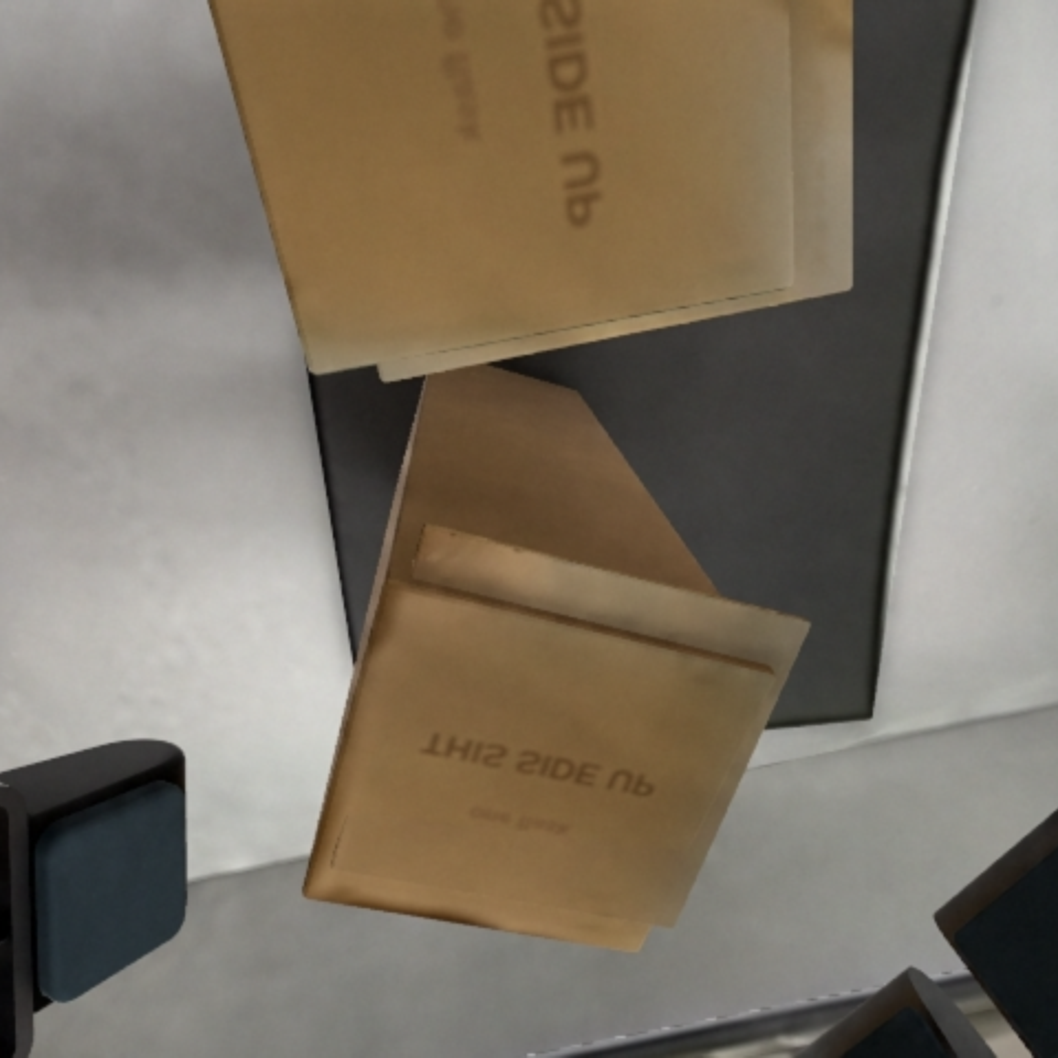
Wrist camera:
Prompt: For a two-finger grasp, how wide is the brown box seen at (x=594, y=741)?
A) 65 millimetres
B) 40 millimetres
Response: A

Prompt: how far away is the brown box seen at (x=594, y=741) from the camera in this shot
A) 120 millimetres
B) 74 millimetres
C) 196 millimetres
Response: A

